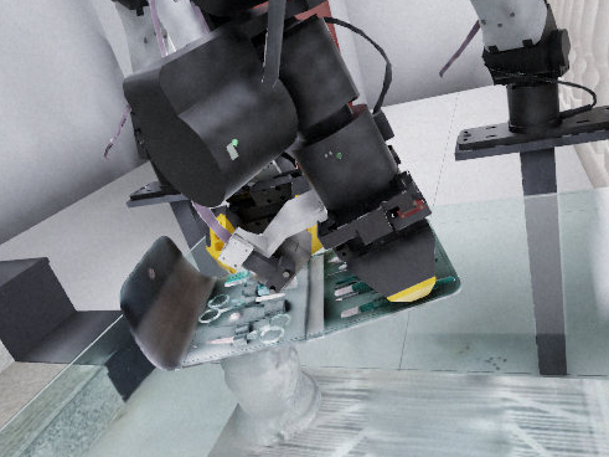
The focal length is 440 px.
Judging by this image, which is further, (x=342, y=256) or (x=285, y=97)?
(x=342, y=256)

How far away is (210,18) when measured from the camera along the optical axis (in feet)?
0.860

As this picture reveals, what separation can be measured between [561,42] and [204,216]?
461 millimetres

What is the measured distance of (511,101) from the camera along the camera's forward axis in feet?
1.891

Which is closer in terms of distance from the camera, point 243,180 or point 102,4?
point 243,180

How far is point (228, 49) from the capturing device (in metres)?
0.213

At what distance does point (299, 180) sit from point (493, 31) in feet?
0.918

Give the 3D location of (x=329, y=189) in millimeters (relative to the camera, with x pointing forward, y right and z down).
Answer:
(277, 15, -24)

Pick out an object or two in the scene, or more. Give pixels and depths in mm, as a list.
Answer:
- dark green manicure case (161, 302): 398 mm

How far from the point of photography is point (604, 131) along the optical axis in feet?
1.758

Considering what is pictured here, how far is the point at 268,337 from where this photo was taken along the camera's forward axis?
1.174 ft

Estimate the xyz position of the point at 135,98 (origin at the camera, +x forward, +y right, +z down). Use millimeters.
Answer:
(209, -79, -60)

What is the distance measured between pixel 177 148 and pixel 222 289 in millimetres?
256

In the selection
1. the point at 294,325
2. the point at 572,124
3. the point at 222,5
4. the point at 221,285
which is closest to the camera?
the point at 222,5

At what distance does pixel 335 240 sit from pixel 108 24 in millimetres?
1353

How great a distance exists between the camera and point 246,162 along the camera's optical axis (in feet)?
0.706

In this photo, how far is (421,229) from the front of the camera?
0.934 ft

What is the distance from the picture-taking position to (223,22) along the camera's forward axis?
269 mm
